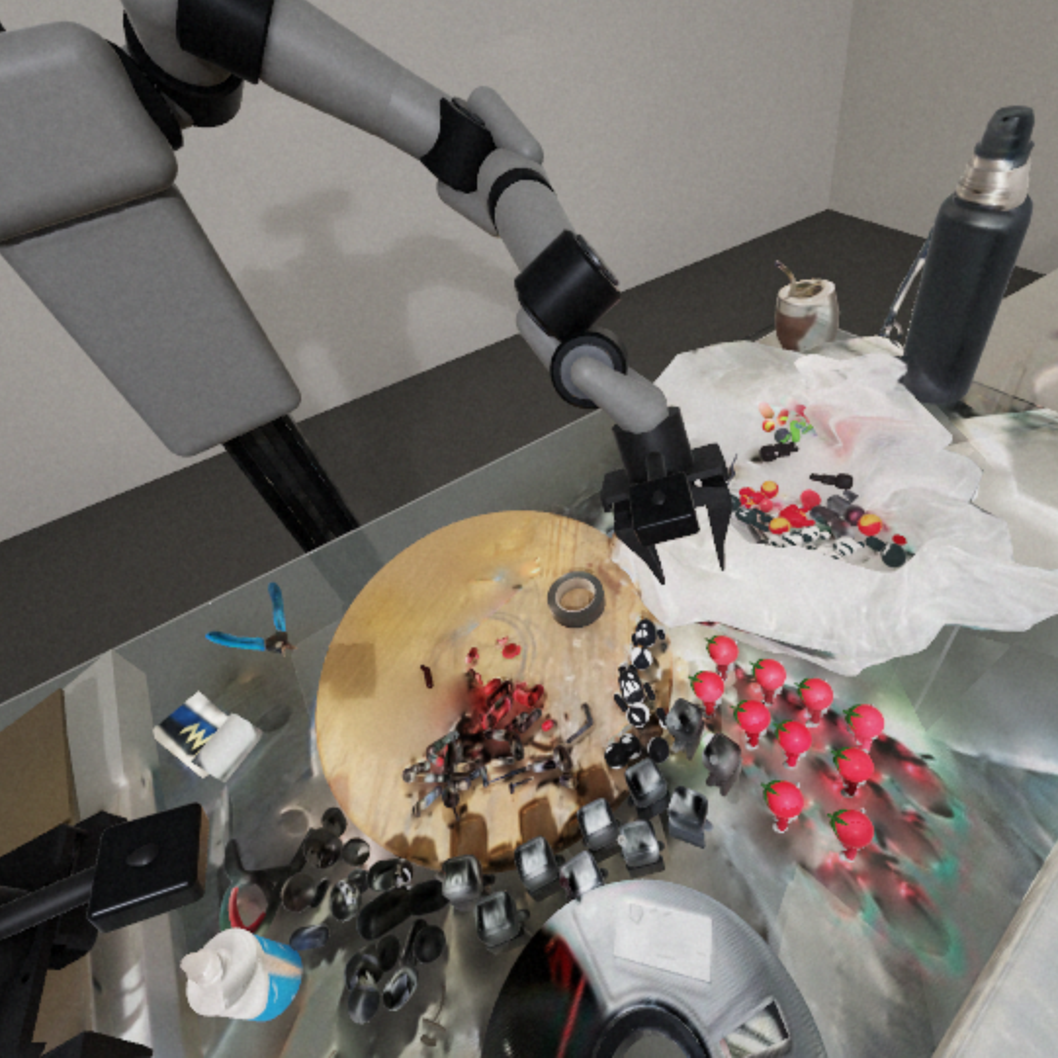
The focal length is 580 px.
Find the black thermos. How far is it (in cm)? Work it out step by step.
Pixel: (943, 360)
Edge pixels: (916, 258), (1004, 290)
Apparent size = √((1004 − 916)² + (290 − 258)²) = 94 px
Actual size ≈ 11.5 cm
Depth = focal length × actual size ÷ apparent size = 580 × 11.5 ÷ 94 = 71.0 cm
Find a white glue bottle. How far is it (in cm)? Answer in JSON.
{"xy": [261, 990], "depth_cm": 39.9}
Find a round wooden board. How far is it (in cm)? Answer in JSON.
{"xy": [439, 587], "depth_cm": 67.1}
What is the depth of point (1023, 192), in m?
0.60
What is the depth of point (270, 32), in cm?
49.6
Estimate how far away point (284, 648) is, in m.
0.66
